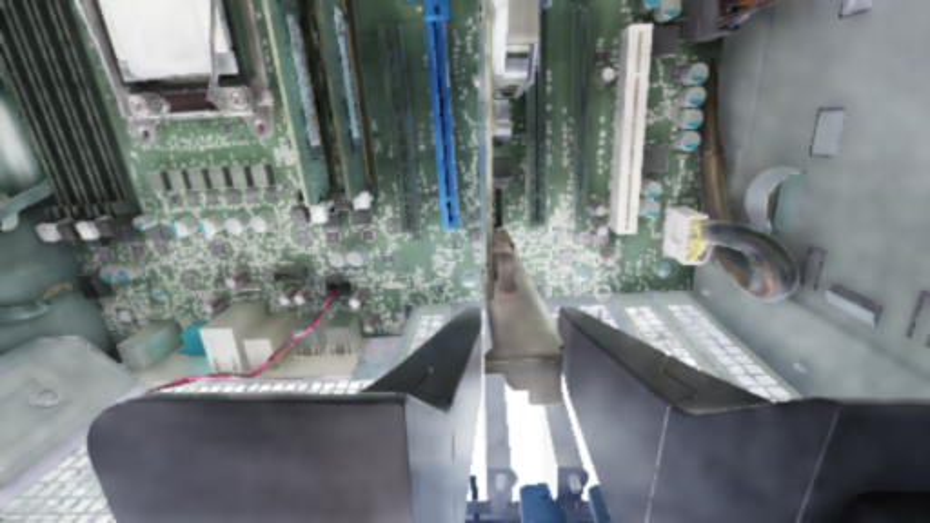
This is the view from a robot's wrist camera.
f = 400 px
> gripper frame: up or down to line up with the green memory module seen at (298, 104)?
It's up in the gripper's frame.
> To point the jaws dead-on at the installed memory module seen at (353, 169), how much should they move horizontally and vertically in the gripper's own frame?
It's 0.062 m left and 0.032 m up.
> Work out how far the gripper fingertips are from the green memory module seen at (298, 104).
0.127 m in a straight line.
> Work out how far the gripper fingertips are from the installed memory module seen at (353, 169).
0.103 m in a straight line.
